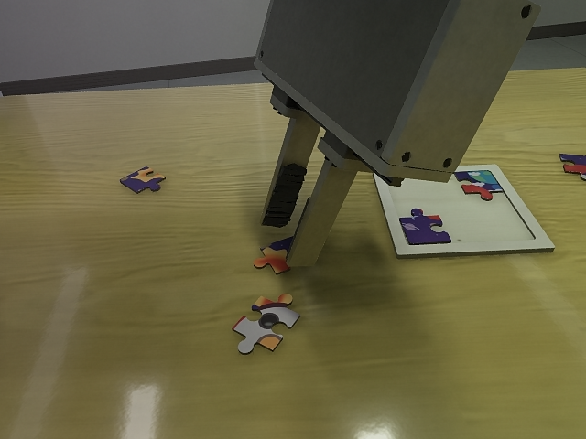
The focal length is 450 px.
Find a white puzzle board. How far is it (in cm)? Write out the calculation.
Position in the image: (504, 234)
Endpoints: (383, 214), (527, 208)
Apparent size = sqrt((527 - 383)^2 + (214 - 208)^2) = 144 px
Real size ≈ 11.1 cm
Distance from the camera = focal length * real size / apparent size = 450 * 11.1 / 144 = 34.7 cm
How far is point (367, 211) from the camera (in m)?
0.361
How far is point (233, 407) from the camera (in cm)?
23.6
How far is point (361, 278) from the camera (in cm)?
30.4
